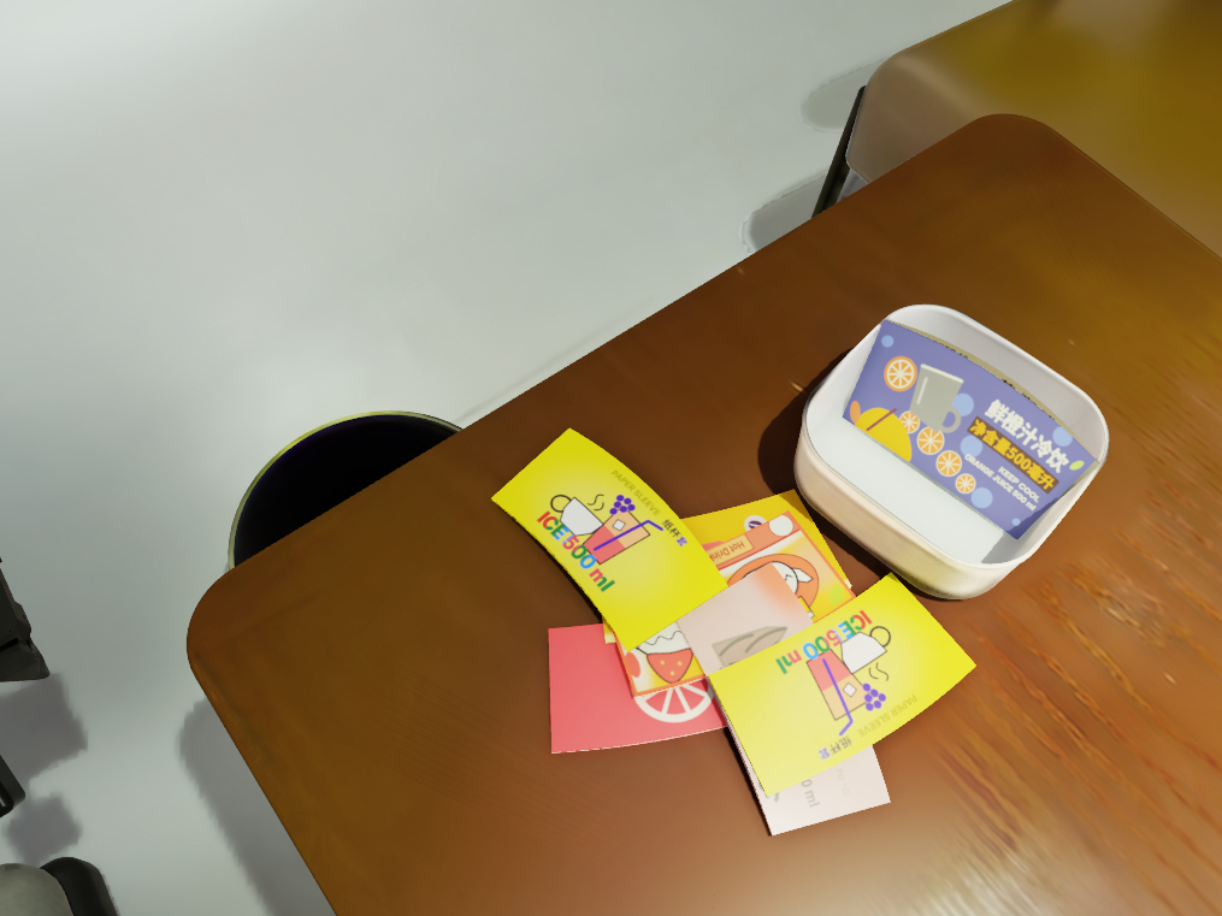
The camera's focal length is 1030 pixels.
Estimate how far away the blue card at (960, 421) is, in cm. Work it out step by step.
Actual span ≈ 11.5 cm
Endpoints: (868, 356), (1062, 493)
Span in the image = sqrt((1062 - 868)^2 + (493 - 356)^2) = 237 px
Distance from the camera = focal length * actual span / span in the image = 1030 * 11.5 / 237 = 50.0 cm
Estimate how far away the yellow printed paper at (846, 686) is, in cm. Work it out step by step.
Actual span ≈ 5.9 cm
Endpoints: (811, 624), (877, 741)
Span in the image = sqrt((877 - 811)^2 + (741 - 624)^2) = 134 px
Distance from the camera = focal length * actual span / span in the image = 1030 * 5.9 / 134 = 45.4 cm
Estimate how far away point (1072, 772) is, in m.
0.466
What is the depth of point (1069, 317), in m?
0.592
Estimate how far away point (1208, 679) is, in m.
0.489
